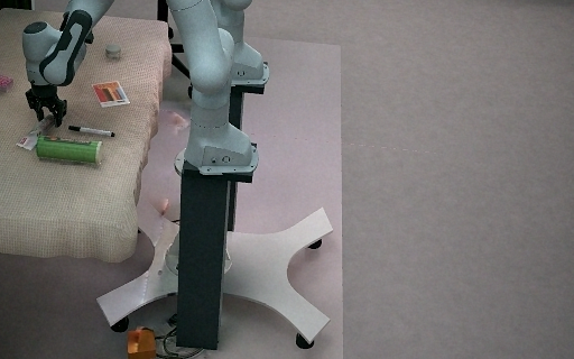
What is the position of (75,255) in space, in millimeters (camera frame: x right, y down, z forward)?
(-600, 215, 2867)

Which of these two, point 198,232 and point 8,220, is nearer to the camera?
point 8,220

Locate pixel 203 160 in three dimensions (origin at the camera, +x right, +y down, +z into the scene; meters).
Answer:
(-0.246, -0.054, 2.976)

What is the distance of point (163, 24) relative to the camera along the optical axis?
3.73m

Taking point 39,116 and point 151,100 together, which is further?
point 151,100

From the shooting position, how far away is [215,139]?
2947 millimetres

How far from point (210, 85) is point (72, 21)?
0.41 meters

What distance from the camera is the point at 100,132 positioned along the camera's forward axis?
3111 mm

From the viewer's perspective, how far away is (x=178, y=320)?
11.058 feet

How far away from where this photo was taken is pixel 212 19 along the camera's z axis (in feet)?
9.03

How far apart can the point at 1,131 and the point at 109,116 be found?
33.5 centimetres

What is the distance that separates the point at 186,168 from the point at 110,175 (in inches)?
8.80

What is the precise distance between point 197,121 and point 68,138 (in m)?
0.40

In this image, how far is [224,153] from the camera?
2.97 m

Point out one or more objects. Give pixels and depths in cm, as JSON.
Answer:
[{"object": "green can", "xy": [75, 153], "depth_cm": 295.9}]

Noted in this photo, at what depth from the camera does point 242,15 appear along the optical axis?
10.872 ft

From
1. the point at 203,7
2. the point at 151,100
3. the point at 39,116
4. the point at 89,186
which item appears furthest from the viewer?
the point at 151,100

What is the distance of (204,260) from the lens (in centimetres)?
320.8
